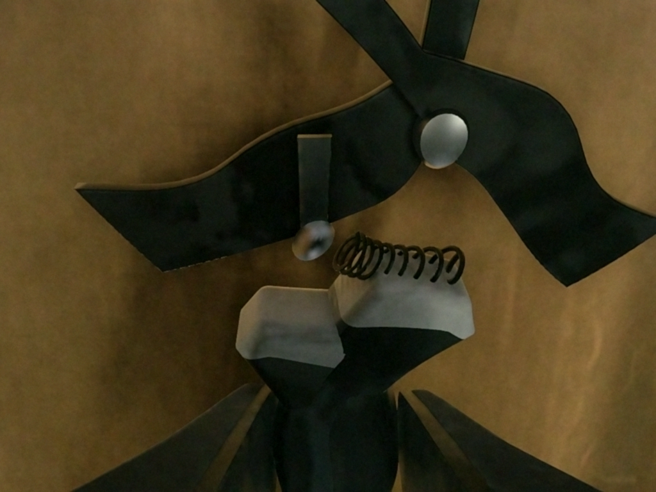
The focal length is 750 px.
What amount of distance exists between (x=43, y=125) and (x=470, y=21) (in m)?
0.078

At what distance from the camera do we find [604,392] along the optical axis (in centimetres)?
15.1

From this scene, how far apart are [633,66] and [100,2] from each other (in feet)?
0.294

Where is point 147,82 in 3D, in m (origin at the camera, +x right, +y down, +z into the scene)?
(-0.031, -0.028, 0.128)

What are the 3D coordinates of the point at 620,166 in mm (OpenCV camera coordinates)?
(52, -14, 133)

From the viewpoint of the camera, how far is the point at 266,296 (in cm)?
11.0

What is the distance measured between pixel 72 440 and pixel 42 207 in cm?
5.1

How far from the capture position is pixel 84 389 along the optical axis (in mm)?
152

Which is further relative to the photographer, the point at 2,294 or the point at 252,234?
the point at 2,294

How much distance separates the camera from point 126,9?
124mm

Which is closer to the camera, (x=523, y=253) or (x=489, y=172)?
(x=489, y=172)

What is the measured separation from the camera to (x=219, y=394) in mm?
151

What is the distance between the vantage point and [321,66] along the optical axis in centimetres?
12.7

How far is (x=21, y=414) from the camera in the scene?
154mm

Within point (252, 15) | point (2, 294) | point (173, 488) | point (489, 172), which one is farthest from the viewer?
point (2, 294)

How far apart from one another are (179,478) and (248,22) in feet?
0.263

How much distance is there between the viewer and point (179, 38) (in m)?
0.126
